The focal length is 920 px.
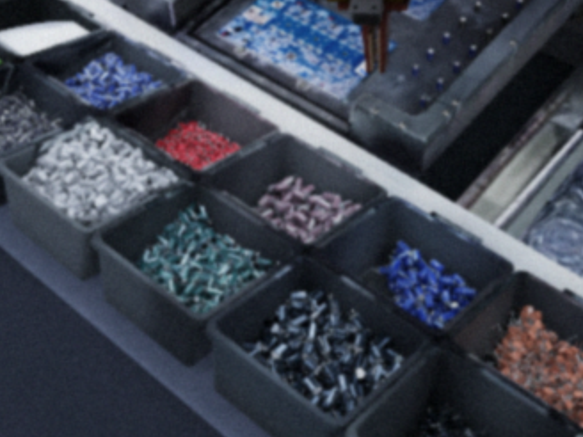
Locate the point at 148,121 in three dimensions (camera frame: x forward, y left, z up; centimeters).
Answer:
(87.1, 13.7, 9.3)

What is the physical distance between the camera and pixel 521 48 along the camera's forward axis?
34.97 inches

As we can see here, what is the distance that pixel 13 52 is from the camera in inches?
34.56

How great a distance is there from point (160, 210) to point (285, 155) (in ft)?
0.53

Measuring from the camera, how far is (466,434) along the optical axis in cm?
66.8

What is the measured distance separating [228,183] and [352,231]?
12.0 cm

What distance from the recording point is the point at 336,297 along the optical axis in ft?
2.35

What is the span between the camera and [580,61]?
1070 mm

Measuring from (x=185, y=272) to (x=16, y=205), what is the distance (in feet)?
0.51

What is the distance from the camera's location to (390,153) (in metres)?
0.86

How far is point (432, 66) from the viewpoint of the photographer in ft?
3.04

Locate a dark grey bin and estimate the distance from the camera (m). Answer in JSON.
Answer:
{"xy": [173, 318], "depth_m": 0.670}

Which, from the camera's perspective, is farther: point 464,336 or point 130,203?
point 130,203

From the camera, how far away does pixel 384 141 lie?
85.0cm

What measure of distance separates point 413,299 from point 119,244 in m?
0.24

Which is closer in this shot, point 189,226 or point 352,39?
point 189,226

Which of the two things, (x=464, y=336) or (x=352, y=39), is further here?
(x=352, y=39)

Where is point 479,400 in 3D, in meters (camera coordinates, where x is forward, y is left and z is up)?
(0.668, -0.127, -0.124)
